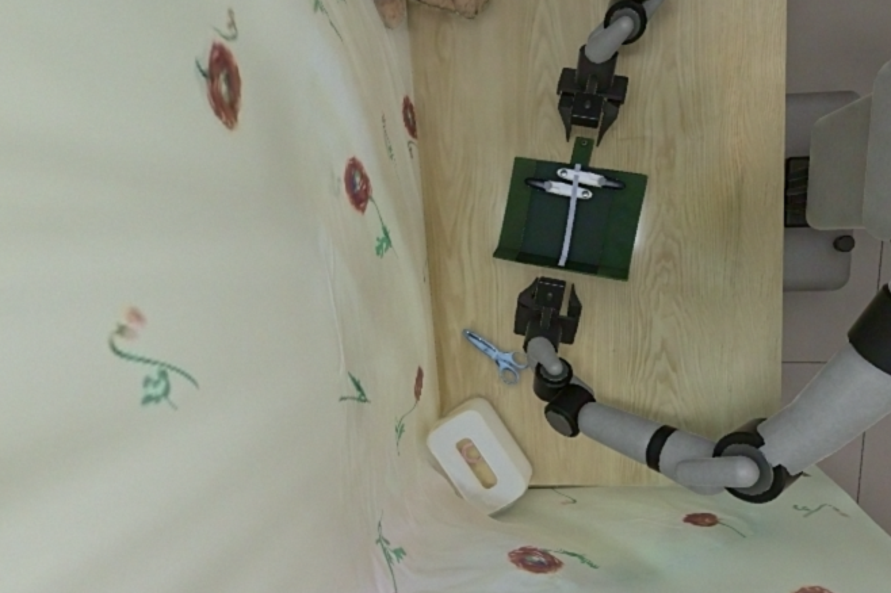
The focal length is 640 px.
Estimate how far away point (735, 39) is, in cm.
101.3
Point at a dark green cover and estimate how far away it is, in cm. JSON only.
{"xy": [539, 222], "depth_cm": 110.7}
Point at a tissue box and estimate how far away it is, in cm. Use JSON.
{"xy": [493, 439], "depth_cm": 110.9}
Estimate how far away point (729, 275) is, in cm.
108.1
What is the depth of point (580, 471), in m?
1.184
